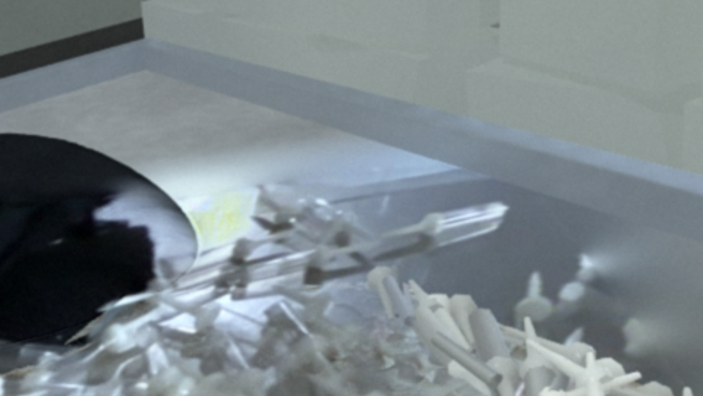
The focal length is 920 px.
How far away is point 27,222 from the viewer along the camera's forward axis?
56.1 cm

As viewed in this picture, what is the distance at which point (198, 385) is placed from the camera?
1.345ft

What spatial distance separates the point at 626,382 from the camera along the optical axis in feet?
1.25

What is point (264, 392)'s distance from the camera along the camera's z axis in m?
0.40

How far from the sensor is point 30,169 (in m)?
0.67

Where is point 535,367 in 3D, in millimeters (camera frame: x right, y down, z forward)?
(76, 71, 393)

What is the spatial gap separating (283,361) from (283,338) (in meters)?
0.02

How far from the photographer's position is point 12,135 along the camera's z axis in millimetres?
757

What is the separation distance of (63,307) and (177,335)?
6.7 cm

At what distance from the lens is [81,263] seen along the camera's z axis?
50.7cm

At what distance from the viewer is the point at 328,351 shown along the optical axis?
43.4 cm

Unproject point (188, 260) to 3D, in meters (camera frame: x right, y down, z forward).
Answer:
(-0.098, 0.037, 0.542)

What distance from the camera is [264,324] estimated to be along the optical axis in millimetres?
465

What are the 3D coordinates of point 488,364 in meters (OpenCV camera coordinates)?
(0.057, 0.071, 0.395)
